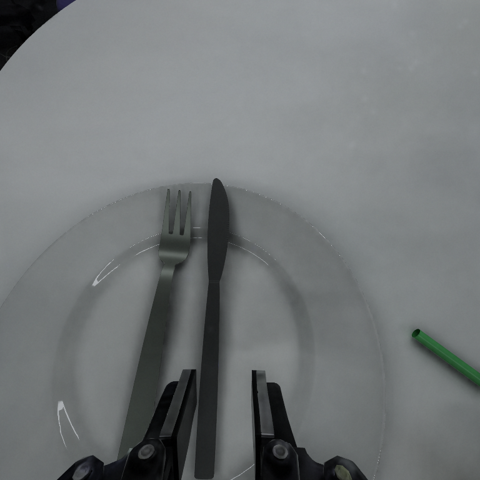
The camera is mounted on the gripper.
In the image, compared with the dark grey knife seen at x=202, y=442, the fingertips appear higher.
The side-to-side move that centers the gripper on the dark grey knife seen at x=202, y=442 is 0.5 inches to the left.
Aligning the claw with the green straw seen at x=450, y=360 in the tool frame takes 6.4 inches to the right and 0.6 inches down.
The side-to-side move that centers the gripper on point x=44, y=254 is 5.4 inches to the left.
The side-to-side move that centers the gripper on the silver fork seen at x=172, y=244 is 1.9 inches to the left.
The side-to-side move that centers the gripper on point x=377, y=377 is 3.7 inches to the right.
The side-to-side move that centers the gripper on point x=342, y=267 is 3.3 inches to the right.
